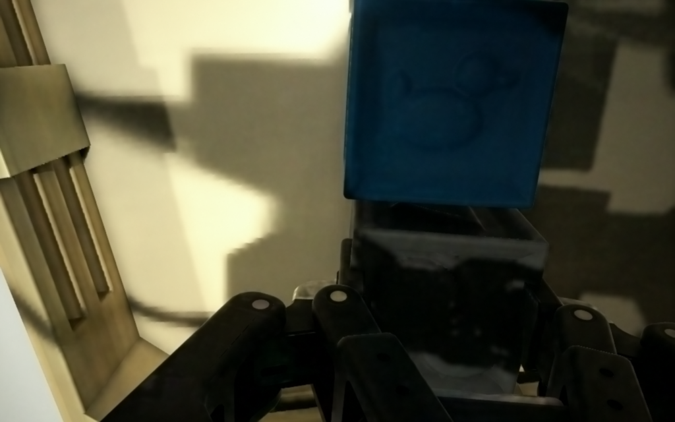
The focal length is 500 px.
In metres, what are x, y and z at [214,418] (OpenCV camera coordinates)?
(-0.024, 0.041, 0.099)

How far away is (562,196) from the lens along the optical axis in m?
0.195

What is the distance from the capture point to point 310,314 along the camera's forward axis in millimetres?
123

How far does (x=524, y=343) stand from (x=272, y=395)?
2.79 inches

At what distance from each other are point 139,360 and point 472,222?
148 mm

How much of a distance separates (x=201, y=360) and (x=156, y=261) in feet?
0.401

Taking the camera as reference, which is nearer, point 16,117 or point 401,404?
point 401,404

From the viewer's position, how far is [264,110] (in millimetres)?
186

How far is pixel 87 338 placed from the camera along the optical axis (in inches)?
7.08

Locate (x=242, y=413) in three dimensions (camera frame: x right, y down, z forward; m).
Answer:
(-0.022, 0.046, 0.113)

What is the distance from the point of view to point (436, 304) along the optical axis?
0.471 ft

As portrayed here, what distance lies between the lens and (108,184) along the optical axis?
196 mm

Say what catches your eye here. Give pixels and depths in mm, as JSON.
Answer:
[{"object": "blue block", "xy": [423, 128], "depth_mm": 135}]

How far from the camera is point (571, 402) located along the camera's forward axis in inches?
3.53

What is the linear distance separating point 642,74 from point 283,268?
154mm

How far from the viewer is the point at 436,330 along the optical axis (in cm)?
14.8

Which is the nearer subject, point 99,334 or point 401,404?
point 401,404

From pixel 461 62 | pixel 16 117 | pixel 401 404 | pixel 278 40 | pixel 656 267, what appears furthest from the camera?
pixel 656 267
